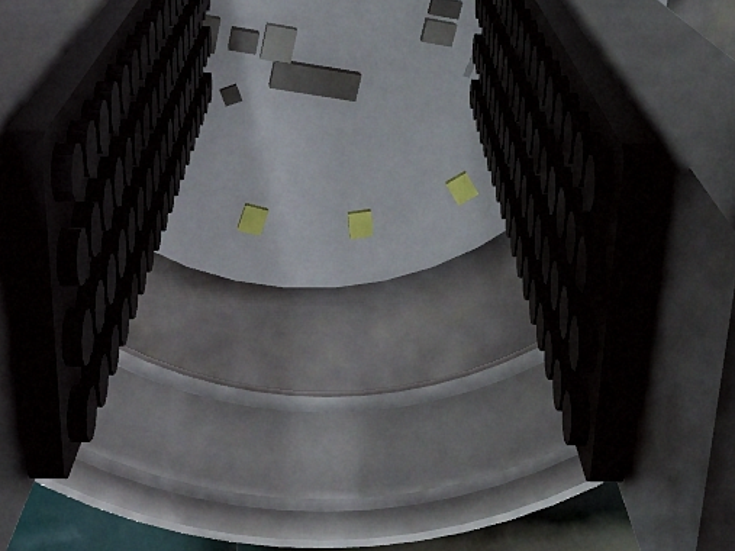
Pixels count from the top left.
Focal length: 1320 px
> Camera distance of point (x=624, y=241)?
0.068 metres from the camera.
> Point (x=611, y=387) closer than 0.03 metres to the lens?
no
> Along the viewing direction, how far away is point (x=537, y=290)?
0.089 metres, roughly.
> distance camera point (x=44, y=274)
Roughly 0.068 metres.
